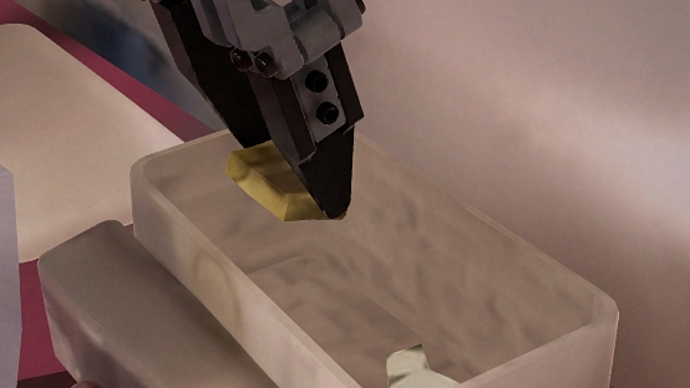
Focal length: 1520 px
(1) Camera-to-point at 66,167 range?
Solution: Around 50.8 cm.
(2) Camera-to-flat box located at 161,342 range?
Solution: Around 39.7 cm.
(3) Camera-to-point at 344,154 range?
Solution: Around 38.4 cm.
(4) Camera-to-point at 329,37 range?
Solution: Around 33.8 cm.
(5) Camera-to-point at 521,306 range?
Solution: Around 40.9 cm.
(6) Camera-to-point at 380,367 range?
Solution: Around 44.2 cm.
(7) What's the depth to the point at 316,185?
Solution: Roughly 38.4 cm.
